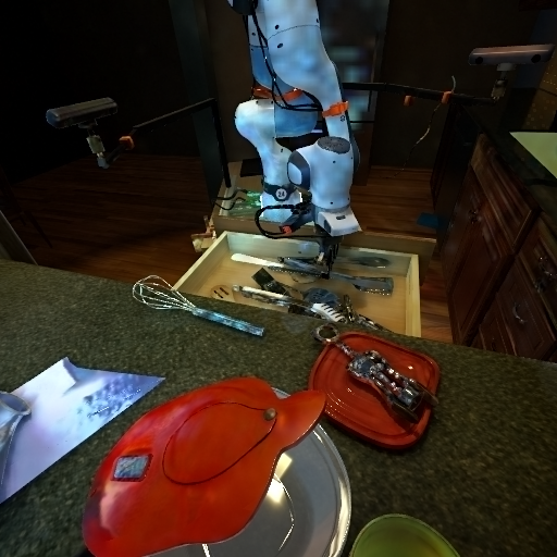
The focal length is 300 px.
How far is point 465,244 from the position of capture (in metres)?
1.522

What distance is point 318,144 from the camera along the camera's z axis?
0.617 meters

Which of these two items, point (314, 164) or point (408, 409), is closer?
point (408, 409)

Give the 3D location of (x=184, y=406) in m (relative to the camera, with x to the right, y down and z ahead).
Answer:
(-0.103, 0.139, 0.328)

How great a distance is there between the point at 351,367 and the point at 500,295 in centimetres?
93.5

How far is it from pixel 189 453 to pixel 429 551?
20.2cm

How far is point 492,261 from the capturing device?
3.780ft

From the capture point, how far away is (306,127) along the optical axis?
91.3 cm

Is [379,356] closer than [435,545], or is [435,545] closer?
[435,545]

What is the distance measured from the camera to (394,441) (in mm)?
351

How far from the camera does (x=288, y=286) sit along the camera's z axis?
0.854m

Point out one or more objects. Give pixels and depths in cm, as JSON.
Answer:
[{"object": "white paper", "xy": [40, 442], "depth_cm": 38.7}, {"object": "metal utensil", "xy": [325, 298], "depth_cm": 78.5}, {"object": "cabinet door", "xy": [472, 203], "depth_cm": 152.2}, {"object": "red rounded slab", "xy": [219, 472], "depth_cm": 25.0}]

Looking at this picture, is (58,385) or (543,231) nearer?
(58,385)

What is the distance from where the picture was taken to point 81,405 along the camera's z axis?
425mm

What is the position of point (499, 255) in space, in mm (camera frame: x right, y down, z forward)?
(811, -86, 1103)

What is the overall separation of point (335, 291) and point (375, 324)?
15.9cm

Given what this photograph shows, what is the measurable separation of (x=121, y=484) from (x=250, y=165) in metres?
1.685

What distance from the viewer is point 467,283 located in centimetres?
139.6
